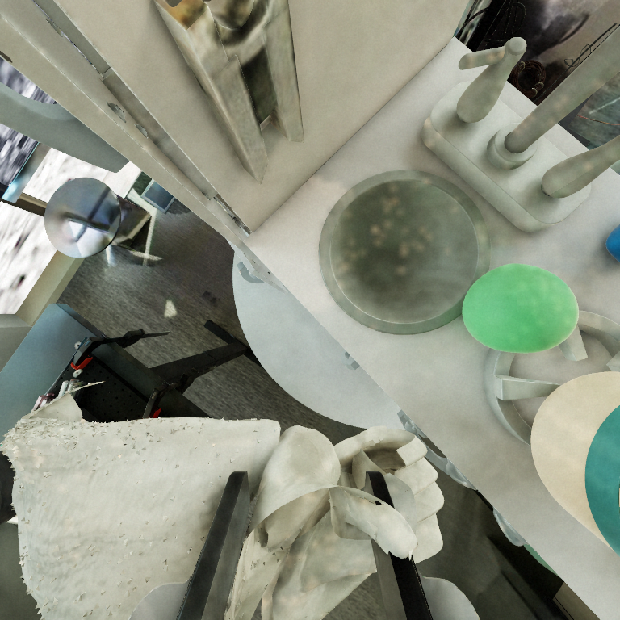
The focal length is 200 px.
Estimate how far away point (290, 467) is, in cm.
8.0
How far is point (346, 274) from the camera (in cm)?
24.9
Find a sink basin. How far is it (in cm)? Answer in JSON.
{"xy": [380, 276], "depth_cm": 26.3}
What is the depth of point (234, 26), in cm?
7.4
